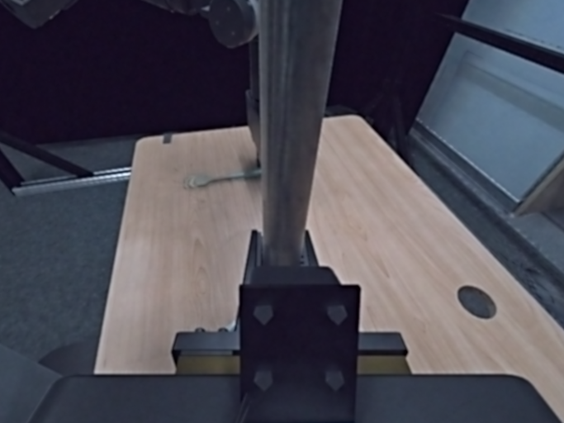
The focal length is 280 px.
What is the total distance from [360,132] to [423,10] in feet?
3.189

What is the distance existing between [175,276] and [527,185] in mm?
1574

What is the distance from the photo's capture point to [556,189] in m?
1.310

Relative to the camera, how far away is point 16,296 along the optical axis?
984mm

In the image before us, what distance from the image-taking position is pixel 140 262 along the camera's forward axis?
1.392 ft

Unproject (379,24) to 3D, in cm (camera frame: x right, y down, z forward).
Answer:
(49.0, -97.7, 143.7)

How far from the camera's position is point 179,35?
132.9 cm

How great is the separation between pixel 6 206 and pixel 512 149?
245.3 cm

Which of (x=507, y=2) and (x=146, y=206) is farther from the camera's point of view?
(x=507, y=2)

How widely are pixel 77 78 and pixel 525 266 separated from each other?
2.263m

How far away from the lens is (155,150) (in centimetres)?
62.6

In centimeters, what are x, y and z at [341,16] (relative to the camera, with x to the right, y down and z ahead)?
(30.2, -105.2, 146.7)

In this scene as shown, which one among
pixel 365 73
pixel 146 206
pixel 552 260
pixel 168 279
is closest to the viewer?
pixel 168 279

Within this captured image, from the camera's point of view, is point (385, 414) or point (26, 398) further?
point (26, 398)

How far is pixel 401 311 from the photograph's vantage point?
1.314 ft

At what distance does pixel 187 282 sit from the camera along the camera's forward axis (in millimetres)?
406

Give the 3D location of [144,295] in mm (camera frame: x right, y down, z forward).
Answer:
(-203, 119, 389)

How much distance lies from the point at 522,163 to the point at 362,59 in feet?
3.172

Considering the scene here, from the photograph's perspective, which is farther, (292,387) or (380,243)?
(380,243)

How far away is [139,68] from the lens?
1384mm

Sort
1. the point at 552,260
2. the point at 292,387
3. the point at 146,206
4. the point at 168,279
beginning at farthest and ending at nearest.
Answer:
the point at 552,260 → the point at 146,206 → the point at 168,279 → the point at 292,387

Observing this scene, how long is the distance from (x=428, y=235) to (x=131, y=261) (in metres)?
0.498

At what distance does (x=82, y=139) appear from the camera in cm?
158.7
